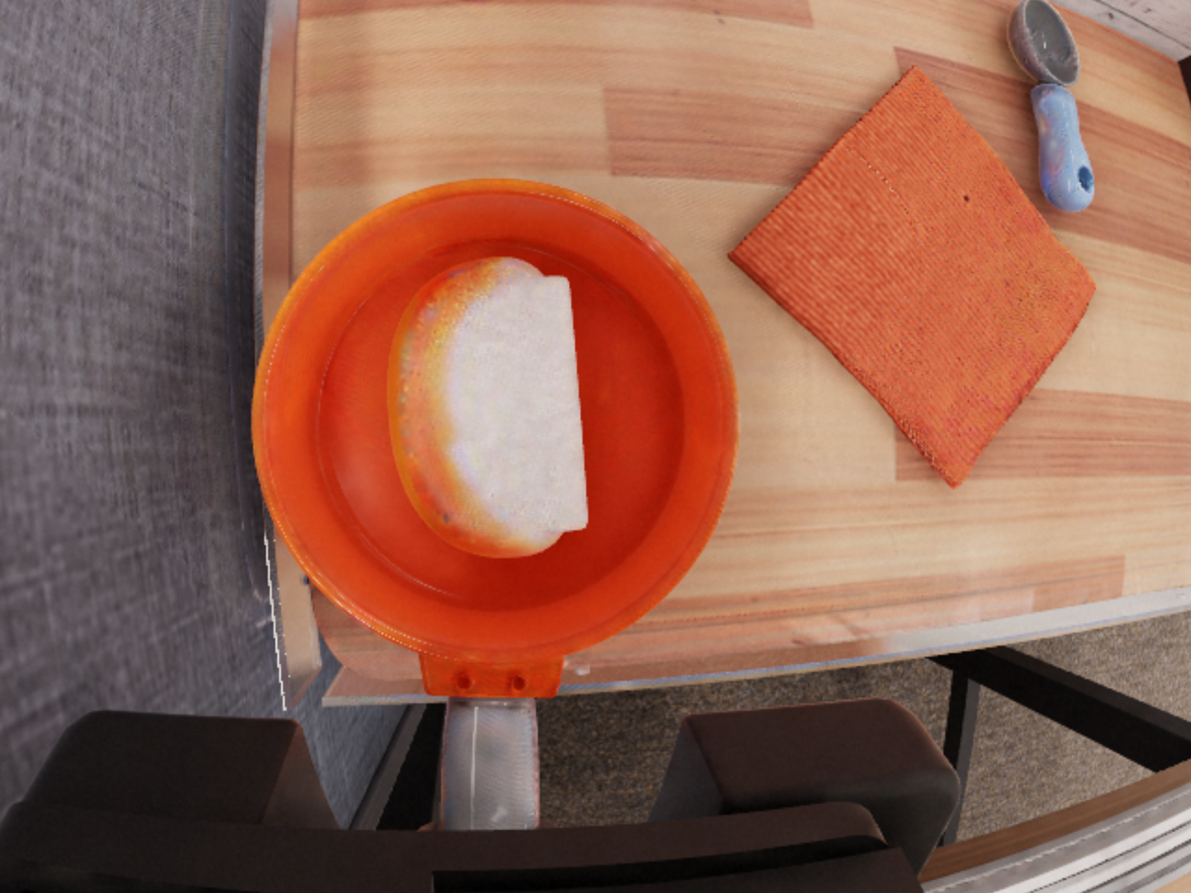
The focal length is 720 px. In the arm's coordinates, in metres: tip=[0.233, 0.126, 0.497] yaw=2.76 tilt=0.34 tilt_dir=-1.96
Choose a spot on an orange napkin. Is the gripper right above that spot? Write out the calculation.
Orange napkin: at (877, 261)
Where the gripper would land: (478, 535)
Error right in the image ≈ 0.119 m
Error up in the image ≈ 0.144 m
Image right, in the arm's axes = (cos(yaw), sin(yaw)) = (cos(2.76), sin(2.76)) = (-0.928, 0.372)
Image up, in the arm's axes = (-sin(yaw), cos(yaw)) = (-0.372, -0.928)
Move = error right × image right + error up × image up = 0.119 × (-0.928, 0.372) + 0.144 × (-0.372, -0.928) = (-0.164, -0.089) m
Goal = tip + move = (0.233, 0.126) + (-0.164, -0.089) = (0.069, 0.037) m
Distance to move = √((-0.164)² + (-0.089)²) = 0.187 m
Lined up (within 0.02 m)? 0.187 ≥ 0.02, so no
